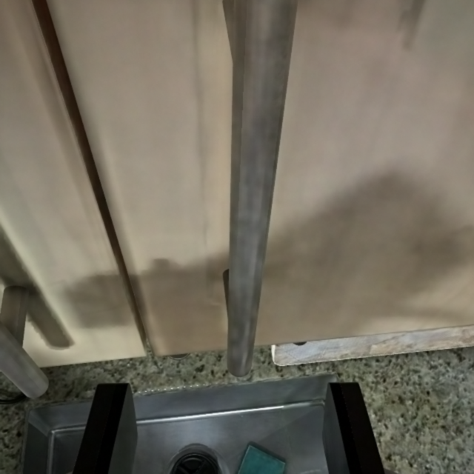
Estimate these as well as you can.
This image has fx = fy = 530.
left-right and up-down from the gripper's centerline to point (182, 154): 0.6 inches left / 1.9 inches up
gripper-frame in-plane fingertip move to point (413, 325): 4.1 inches right / 3.4 inches down
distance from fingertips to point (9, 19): 4.2 inches
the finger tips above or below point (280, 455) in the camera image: above
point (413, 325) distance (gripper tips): 7.6 inches
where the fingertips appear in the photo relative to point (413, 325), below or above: below
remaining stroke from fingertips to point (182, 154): 2.2 inches
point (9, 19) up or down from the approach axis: up
